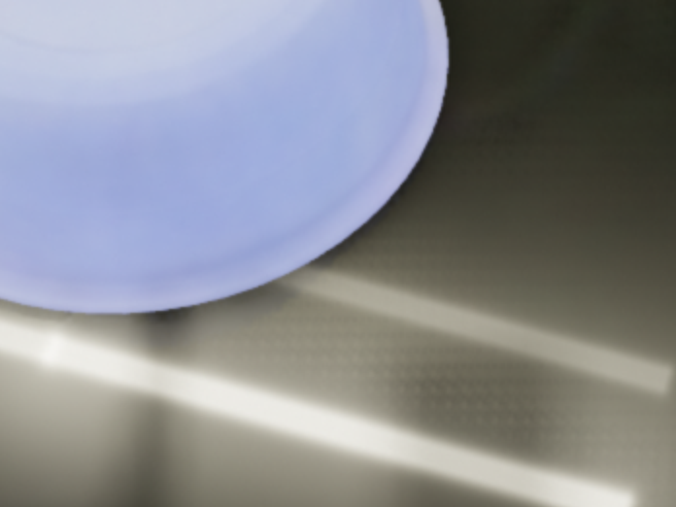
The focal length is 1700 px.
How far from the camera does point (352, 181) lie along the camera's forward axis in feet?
0.99

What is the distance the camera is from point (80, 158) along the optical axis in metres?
0.28

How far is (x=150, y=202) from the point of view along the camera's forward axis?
0.28 m

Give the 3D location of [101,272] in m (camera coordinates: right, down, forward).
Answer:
(-0.040, 0.003, 0.293)

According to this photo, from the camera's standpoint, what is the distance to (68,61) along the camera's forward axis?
0.916 ft

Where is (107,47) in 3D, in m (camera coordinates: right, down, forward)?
(-0.038, -0.034, 0.282)

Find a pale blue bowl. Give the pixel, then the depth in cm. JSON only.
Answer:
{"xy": [272, 57], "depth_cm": 28.2}

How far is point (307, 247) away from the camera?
29.9 centimetres

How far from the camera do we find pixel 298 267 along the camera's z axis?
298 mm

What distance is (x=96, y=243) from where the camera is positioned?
0.949 feet

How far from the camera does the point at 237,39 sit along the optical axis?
28.1 cm
